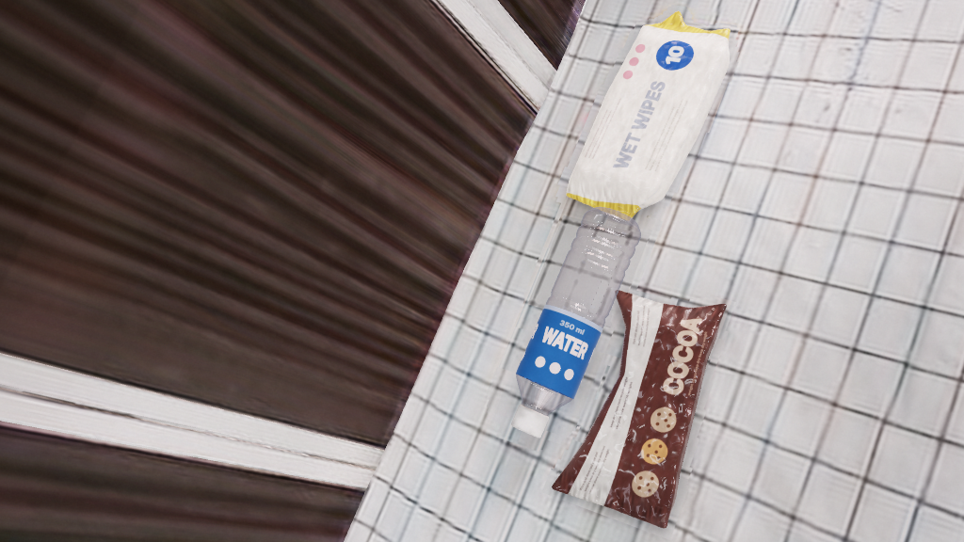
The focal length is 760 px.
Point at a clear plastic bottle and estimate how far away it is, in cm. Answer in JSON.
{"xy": [556, 327], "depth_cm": 70.3}
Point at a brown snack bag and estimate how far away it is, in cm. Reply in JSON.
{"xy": [645, 472], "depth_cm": 65.1}
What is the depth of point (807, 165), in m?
0.688
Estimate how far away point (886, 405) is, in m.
0.587
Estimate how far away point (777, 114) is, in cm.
72.2
